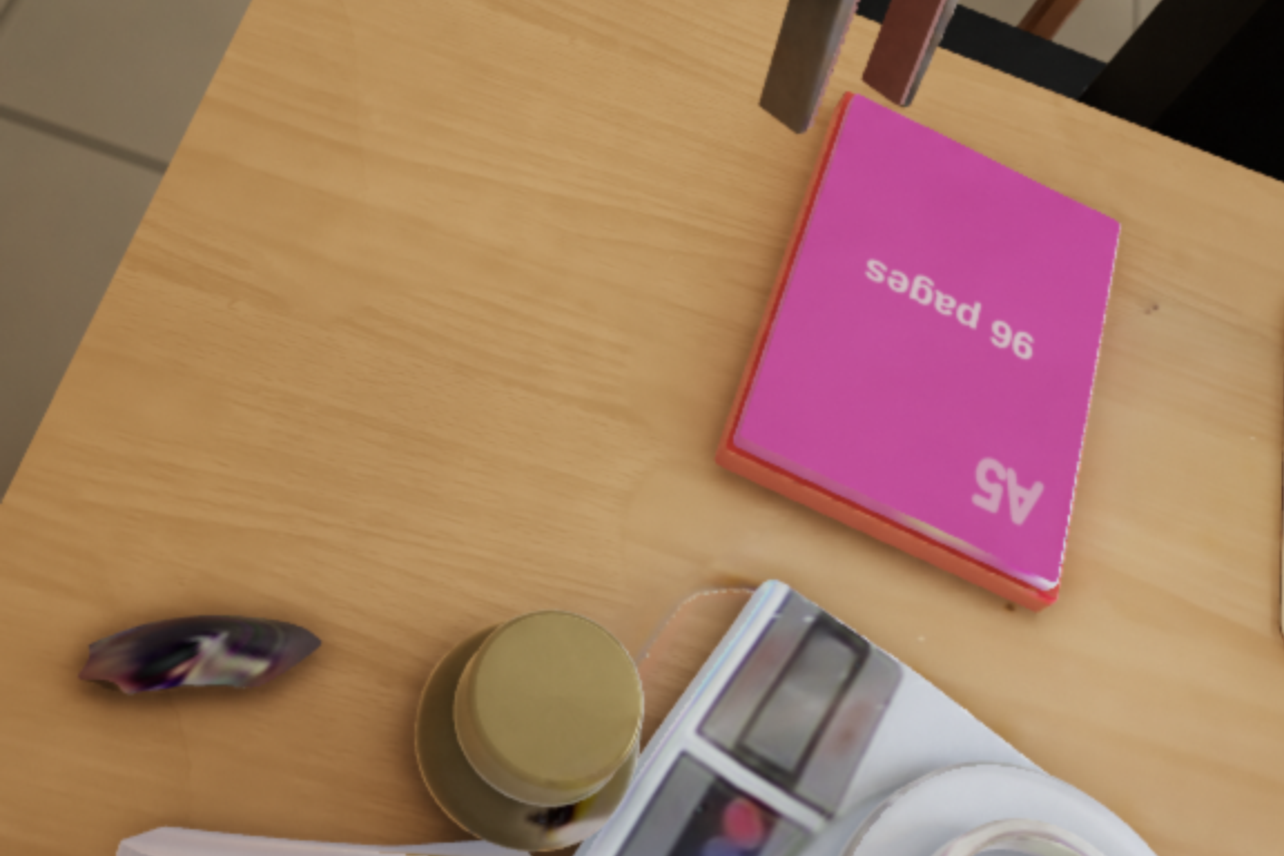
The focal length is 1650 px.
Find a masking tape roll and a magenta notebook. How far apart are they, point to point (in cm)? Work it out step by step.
Masking tape roll: at (1015, 837), depth ≈ 56.7 cm
Magenta notebook: at (941, 324), depth ≈ 72.2 cm
Offset across the image ≈ 16.7 cm
Depth offset = 72.2 - 56.7 = 15.5 cm
Straight-line distance = √(offset across the image² + depth offset²) = √(16.7² + 15.5²) = 22.8 cm
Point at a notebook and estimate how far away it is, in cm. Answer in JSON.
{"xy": [832, 504], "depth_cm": 66.4}
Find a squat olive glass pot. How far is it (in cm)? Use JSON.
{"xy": [489, 808], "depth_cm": 53.8}
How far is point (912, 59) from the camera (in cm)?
58.8
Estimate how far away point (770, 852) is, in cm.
56.8
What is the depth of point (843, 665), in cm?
61.7
